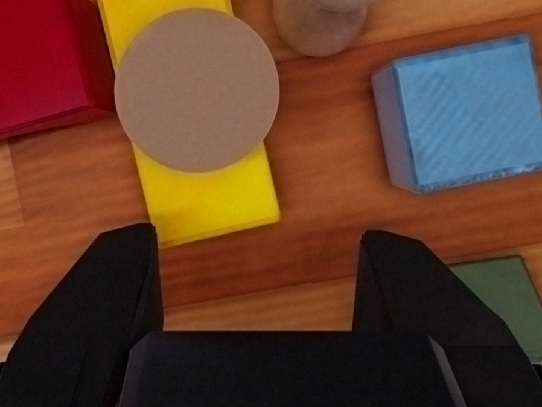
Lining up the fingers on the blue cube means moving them 4.9 cm right and 2.9 cm up.
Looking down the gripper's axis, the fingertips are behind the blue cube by 2.6 cm.
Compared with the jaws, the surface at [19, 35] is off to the left.
